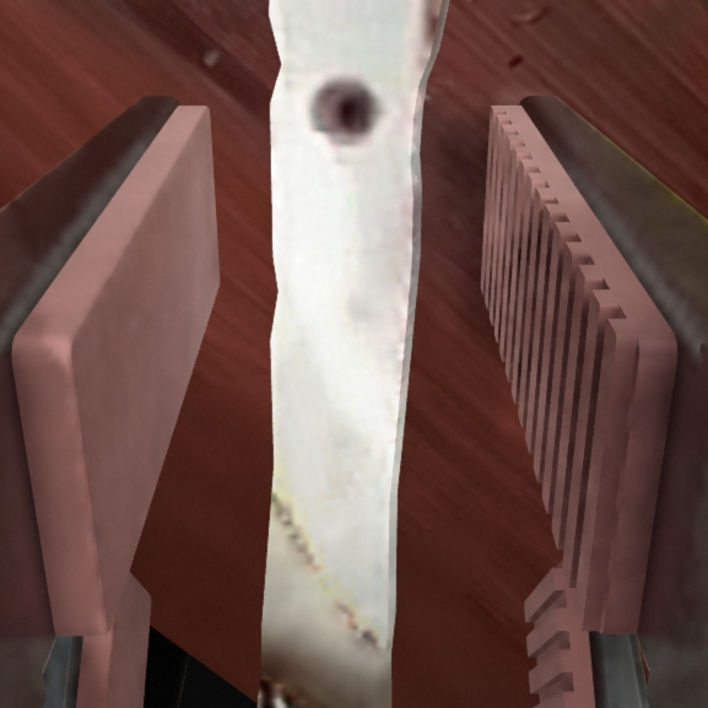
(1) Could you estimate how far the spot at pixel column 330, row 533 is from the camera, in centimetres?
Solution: Somewhere near 12.4 centimetres.
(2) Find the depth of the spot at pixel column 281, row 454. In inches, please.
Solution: About 4.7 inches from the camera.
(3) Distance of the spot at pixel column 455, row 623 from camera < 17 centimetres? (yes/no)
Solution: No
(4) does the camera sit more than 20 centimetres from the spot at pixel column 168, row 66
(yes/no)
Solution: Yes
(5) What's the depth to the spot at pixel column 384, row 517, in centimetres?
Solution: 12.3 centimetres, roughly.
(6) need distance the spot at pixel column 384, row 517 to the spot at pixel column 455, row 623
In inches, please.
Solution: Straight line: 10.0 inches.
